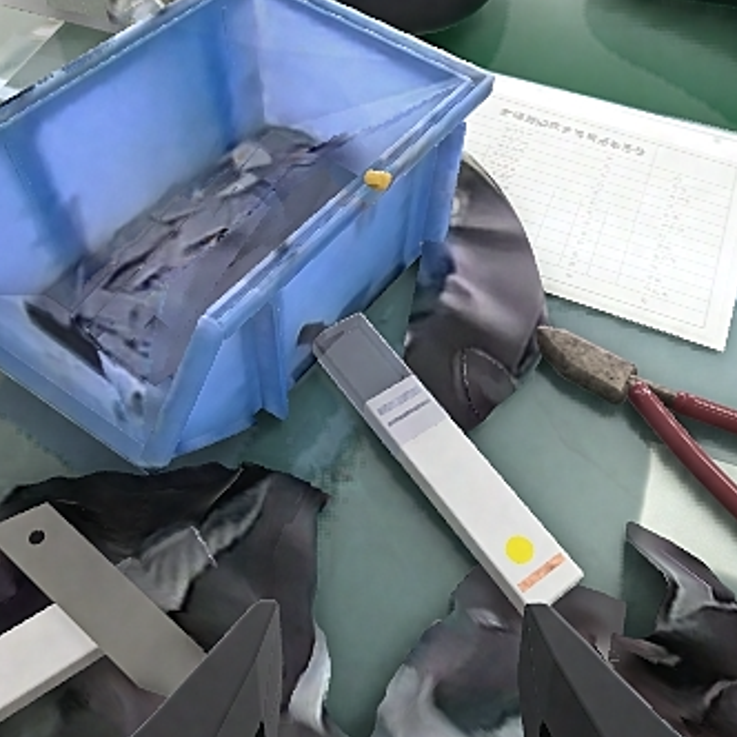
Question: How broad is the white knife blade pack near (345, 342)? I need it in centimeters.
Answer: roughly 2.3 cm

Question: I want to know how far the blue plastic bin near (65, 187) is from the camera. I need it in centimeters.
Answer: Roughly 27.3 cm from the viewpoint.

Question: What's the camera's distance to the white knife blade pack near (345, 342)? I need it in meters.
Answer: Approximately 0.281 m.

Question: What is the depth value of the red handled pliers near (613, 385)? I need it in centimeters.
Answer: It's about 28.1 cm away.

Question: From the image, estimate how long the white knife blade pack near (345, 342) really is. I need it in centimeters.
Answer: I'd guess 12.3 cm.

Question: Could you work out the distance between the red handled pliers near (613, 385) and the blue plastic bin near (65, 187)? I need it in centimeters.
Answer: roughly 21.0 cm

